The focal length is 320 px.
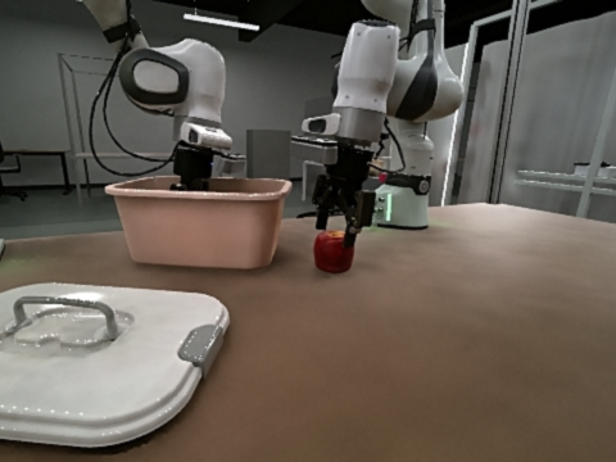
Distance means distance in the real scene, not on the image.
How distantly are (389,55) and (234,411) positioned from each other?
0.506m

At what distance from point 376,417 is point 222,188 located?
0.583 meters

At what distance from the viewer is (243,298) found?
481mm

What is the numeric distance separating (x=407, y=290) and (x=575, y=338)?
0.678ft

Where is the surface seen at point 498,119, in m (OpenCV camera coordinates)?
(0.740, -0.436, 1.337)

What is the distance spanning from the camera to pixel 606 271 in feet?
2.232

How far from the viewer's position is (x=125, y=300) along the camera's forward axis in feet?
1.341

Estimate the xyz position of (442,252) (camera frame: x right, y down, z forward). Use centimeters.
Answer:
(29.4, 4.7, 74.7)

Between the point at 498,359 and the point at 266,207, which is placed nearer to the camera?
the point at 498,359

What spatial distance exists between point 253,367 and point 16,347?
0.247 metres

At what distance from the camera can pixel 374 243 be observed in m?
0.788

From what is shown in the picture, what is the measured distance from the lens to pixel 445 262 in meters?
0.683

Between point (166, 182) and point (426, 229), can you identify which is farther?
point (426, 229)

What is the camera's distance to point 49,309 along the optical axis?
1.232 ft

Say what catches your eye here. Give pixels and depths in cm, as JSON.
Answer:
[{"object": "pink box", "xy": [231, 238], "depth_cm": 55.3}, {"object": "apple", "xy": [343, 259], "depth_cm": 57.5}]

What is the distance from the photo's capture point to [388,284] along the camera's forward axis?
0.561 m

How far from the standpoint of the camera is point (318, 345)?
1.246 ft

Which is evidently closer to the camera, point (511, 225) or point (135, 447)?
point (135, 447)
